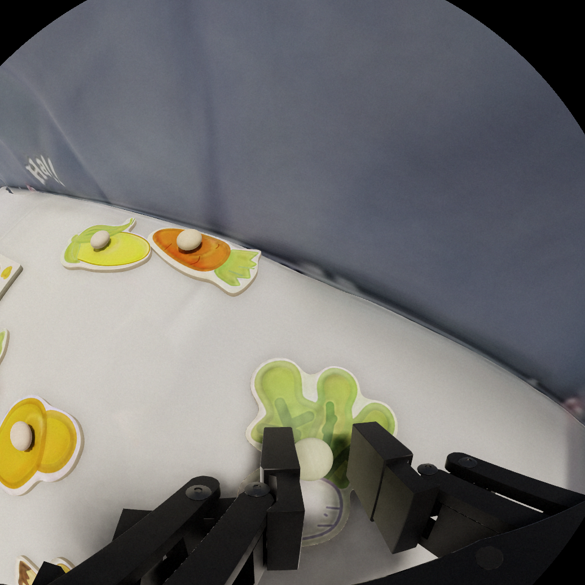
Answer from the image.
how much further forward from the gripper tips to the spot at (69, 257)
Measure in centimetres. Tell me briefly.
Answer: Approximately 6.8 centimeters.
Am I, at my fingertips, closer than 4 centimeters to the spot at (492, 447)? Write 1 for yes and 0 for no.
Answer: 0
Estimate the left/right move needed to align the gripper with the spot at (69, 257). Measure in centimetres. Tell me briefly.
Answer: About 14.4 centimeters to the left, I think.
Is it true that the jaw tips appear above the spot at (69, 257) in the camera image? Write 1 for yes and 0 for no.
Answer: 0.
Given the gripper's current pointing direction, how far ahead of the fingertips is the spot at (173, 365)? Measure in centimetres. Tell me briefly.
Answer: Still 3.4 centimeters.
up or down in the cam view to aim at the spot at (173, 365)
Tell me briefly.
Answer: Up, in the camera frame.
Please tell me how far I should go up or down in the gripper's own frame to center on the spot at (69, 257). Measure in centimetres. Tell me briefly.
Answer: 7.9 centimeters up in the wrist view.
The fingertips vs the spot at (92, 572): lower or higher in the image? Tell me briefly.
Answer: In the image, the fingertips appear higher than the spot at (92, 572).
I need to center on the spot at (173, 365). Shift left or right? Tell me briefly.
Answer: Confirmed: left.
